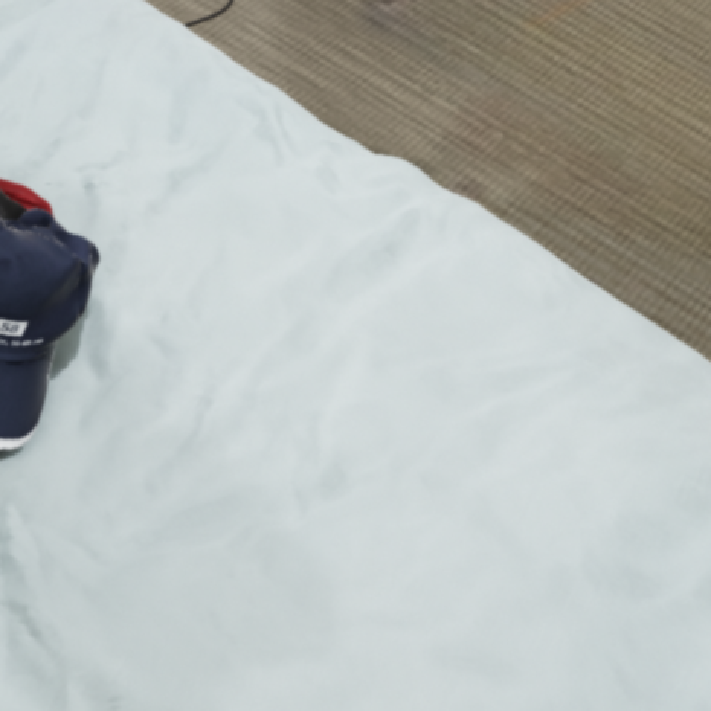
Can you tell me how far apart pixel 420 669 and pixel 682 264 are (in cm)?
162.2

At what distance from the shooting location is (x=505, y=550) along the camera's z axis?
1.484 m

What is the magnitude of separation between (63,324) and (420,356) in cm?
36.0

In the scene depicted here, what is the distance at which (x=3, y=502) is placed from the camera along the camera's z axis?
57.80 inches

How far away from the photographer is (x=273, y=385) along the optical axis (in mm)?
1574

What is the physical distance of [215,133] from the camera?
1.768 metres

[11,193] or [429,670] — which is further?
[11,193]

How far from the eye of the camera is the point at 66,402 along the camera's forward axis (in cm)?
154.4

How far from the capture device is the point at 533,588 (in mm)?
1465

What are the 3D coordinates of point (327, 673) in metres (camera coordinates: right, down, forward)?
(-0.023, 0.271, 1.395)

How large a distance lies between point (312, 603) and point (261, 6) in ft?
6.423

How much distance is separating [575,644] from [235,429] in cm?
38.0

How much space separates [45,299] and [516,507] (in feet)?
1.565

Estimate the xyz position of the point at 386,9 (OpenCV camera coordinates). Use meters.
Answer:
(0.063, -0.710, 3.210)

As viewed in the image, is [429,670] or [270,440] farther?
[270,440]

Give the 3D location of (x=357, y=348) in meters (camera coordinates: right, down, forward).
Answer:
(0.003, -0.008, 1.617)

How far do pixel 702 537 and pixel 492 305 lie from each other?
33.0 cm

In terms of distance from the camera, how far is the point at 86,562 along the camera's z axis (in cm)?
143.7

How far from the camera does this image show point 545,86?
10.271 ft

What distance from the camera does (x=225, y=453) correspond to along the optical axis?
1524 mm
